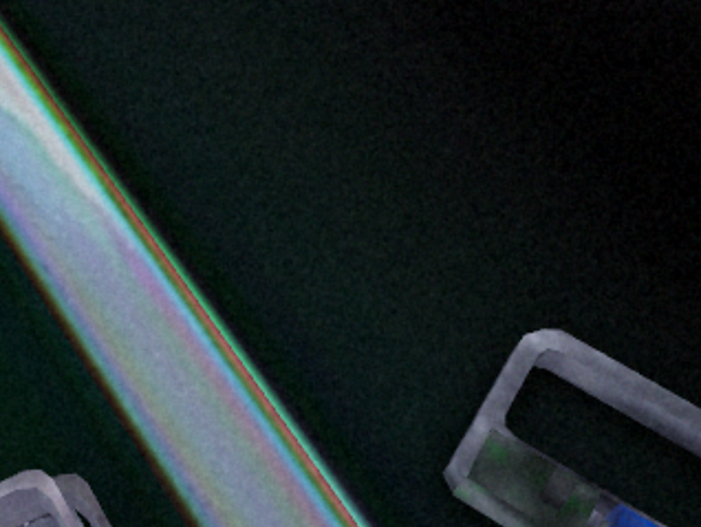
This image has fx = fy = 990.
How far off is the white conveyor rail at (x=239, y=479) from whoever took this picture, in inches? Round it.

10

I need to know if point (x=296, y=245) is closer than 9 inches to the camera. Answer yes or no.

no

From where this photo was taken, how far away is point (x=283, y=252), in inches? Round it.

12

